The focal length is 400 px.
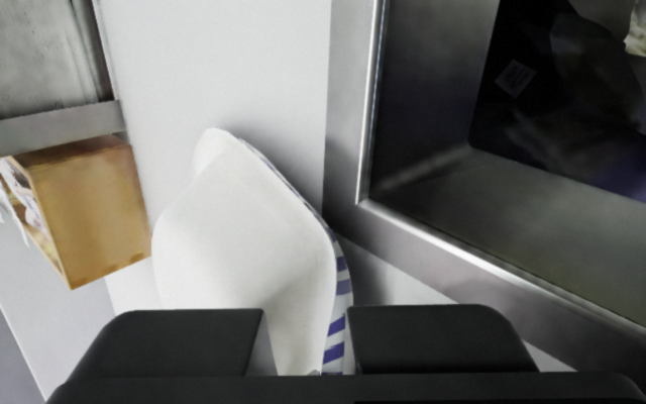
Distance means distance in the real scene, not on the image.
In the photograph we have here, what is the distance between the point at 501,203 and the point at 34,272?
0.470 m

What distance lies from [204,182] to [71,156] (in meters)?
0.150

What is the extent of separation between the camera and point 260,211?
0.141m

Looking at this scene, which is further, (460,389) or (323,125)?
(323,125)

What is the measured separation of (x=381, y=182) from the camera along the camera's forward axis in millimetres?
141

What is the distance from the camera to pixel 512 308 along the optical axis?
108mm

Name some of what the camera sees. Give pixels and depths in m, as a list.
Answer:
- metal napkin holder (108,111): 0.257 m
- small white packet (510,75): 0.376 m

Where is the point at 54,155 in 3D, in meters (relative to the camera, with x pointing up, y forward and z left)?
(0.030, 0.254, 0.169)

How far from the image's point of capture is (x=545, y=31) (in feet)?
1.148

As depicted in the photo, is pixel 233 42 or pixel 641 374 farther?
pixel 233 42

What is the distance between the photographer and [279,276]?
135 millimetres

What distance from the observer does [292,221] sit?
0.138m

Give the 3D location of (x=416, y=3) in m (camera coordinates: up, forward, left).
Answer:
(0.058, 0.118, -0.027)

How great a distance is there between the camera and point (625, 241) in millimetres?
121

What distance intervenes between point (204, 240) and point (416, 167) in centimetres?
8.3

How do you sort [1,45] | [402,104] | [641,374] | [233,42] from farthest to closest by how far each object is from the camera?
[1,45]
[233,42]
[402,104]
[641,374]

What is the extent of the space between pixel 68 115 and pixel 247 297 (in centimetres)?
18.7

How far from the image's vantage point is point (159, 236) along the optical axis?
0.554 feet
